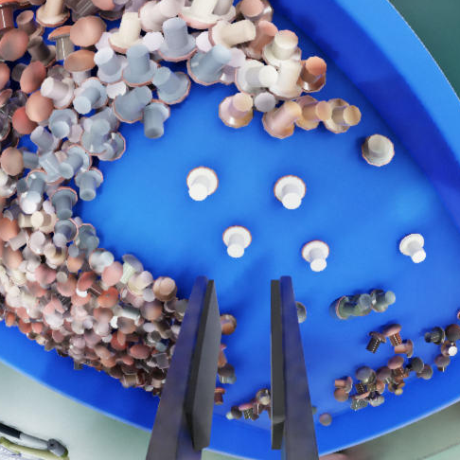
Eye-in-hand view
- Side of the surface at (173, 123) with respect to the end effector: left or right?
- Left
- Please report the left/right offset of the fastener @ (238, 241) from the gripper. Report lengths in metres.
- Left 0.003 m
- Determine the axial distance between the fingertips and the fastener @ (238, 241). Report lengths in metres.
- 0.020 m
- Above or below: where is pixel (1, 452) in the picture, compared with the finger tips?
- Below
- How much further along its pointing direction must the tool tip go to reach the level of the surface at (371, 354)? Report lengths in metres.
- 0.032 m
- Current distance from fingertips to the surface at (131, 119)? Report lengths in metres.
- 0.078 m
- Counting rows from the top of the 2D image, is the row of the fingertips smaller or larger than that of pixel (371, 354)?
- Smaller
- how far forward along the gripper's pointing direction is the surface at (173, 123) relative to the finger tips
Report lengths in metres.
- 0.030 m
